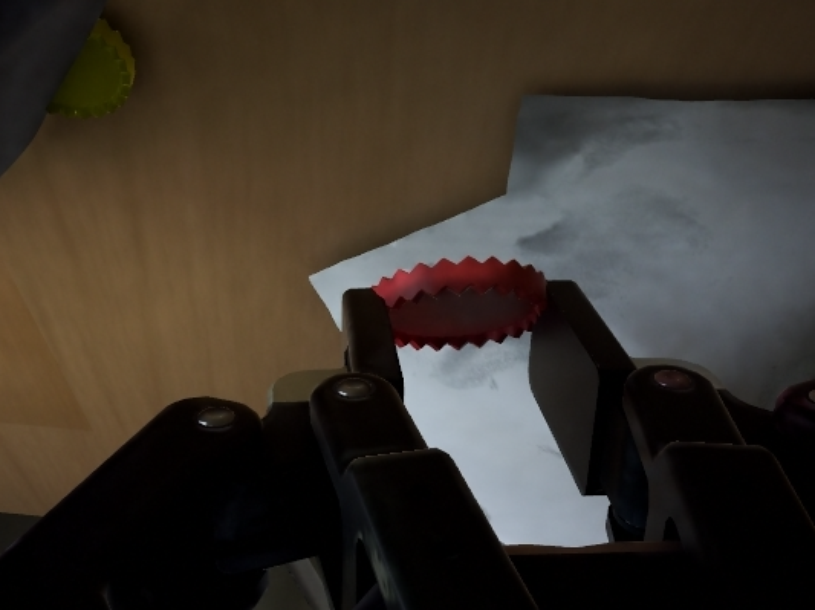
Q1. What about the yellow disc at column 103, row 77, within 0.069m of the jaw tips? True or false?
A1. false

